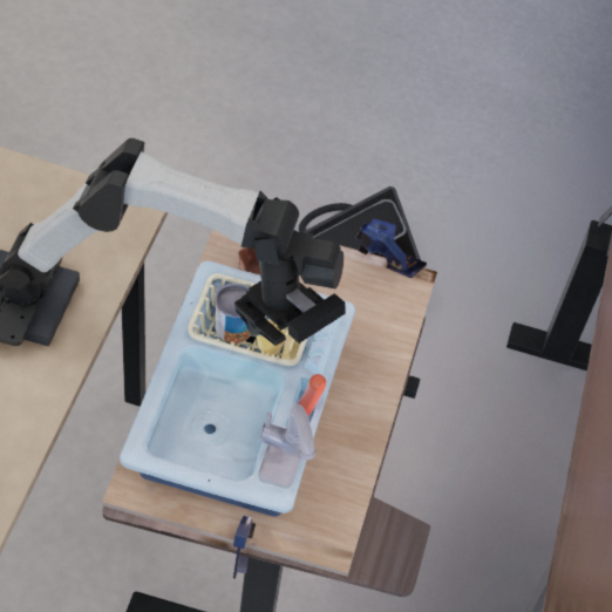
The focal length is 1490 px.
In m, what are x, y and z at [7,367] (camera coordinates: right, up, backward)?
(-0.483, -0.100, -2.452)

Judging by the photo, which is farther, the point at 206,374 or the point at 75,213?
the point at 206,374

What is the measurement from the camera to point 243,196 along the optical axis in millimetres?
2137

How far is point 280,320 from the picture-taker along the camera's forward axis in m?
2.241

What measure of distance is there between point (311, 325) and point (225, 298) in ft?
0.824

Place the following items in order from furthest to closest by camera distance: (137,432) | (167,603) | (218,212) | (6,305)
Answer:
(167,603), (6,305), (137,432), (218,212)

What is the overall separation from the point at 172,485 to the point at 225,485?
0.110 metres

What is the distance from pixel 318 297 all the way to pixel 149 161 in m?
0.343

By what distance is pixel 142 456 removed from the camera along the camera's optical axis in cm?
225.6

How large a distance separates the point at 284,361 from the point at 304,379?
0.138ft

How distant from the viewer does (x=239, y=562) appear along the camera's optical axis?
2300 mm

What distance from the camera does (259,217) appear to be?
2.128 meters

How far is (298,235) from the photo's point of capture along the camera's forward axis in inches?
85.77

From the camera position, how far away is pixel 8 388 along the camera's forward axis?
243.1 cm

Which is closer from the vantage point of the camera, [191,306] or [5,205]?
[191,306]

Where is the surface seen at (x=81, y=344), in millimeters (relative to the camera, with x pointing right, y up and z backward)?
(-370, -63, -2488)

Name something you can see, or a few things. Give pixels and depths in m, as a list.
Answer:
- yellow dish rack (293, 348): 2.423 m
- blue clamp (374, 235): 2.536 m

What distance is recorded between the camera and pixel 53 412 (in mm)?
2414
